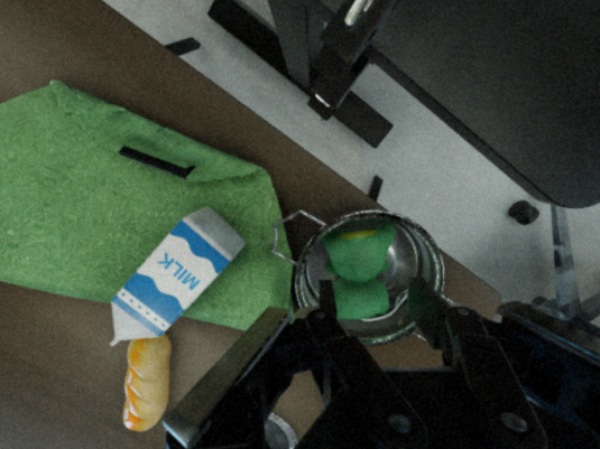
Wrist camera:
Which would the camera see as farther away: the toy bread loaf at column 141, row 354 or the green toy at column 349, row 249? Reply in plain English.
Checking the toy bread loaf at column 141, row 354 against the green toy at column 349, row 249, the farther from the camera turns out to be the toy bread loaf.
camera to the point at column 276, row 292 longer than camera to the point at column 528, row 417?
Yes
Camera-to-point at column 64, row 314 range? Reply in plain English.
From the lens, the point at column 64, row 314 is about 234 millimetres away.
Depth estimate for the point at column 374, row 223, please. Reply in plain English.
The z-distance from the camera to the point at column 374, row 223 is 205 millimetres.
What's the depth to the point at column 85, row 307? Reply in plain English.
From the viewpoint of this photo, the point at column 85, row 307 is 232 millimetres away.
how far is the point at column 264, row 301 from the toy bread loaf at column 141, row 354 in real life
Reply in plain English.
The straight-line distance between the toy bread loaf at column 141, row 354 and the point at column 264, row 301 is 104 millimetres.
